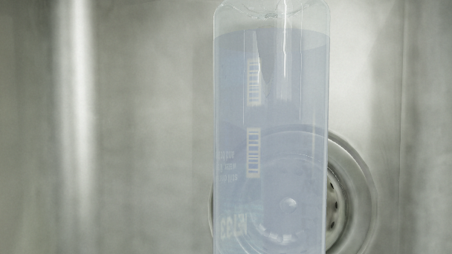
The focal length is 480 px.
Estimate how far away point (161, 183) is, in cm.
34.1
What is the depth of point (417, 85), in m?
0.328
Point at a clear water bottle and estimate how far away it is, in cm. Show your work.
Position in the image: (276, 246)
Opposite edges: (213, 197), (326, 198)
Span in the image = sqrt((326 - 213)**2 + (198 - 197)**2) = 113 px
Physical span ~ 6.8 cm
Distance = focal length * physical span / span in the image = 480 * 6.8 / 113 = 28.9 cm
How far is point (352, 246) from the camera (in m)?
0.344
